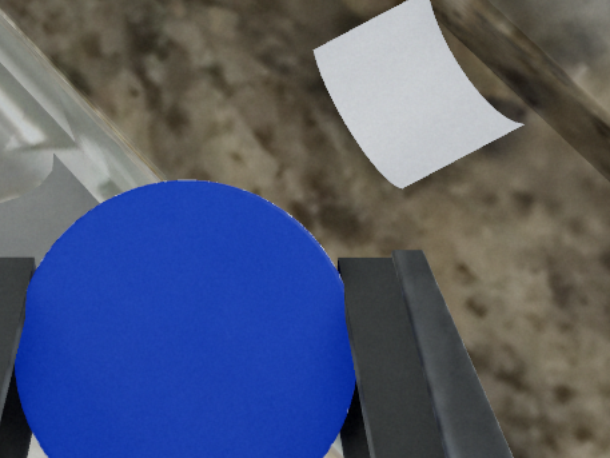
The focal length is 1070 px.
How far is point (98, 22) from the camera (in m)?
0.269
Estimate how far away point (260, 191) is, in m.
0.259
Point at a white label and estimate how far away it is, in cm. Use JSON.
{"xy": [401, 122], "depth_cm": 25.9}
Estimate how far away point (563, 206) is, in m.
0.258
